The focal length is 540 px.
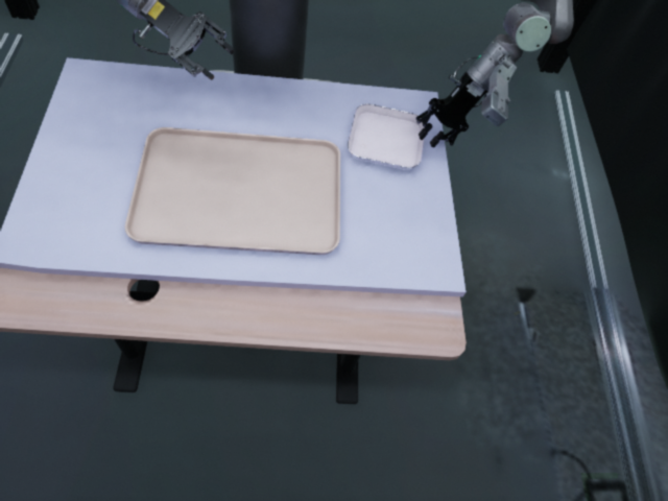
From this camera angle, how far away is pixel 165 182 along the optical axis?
0.999m

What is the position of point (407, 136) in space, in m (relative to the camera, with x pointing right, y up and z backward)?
(0.153, 0.237, -1.121)

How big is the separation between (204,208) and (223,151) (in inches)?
5.38

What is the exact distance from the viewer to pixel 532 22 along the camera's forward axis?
90.1 cm

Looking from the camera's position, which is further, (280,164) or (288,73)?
(288,73)

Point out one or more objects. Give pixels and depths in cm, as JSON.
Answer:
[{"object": "beige rectangular tray", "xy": [263, 177], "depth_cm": 102.7}, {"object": "white dish", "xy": [375, 145], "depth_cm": 109.8}]

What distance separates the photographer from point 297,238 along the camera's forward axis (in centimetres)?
96.7

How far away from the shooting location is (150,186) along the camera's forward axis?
0.991 m

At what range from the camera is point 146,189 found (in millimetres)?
986

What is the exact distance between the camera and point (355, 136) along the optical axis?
110.6cm

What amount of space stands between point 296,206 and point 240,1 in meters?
0.444

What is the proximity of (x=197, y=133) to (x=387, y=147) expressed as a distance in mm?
379

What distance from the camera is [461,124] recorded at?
1.051m

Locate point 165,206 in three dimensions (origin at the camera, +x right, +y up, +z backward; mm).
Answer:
(-303, 80, -972)

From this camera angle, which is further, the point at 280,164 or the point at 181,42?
the point at 280,164

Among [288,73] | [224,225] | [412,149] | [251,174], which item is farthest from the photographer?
[288,73]

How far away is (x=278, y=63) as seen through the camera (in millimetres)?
1201

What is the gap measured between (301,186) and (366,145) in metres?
0.173
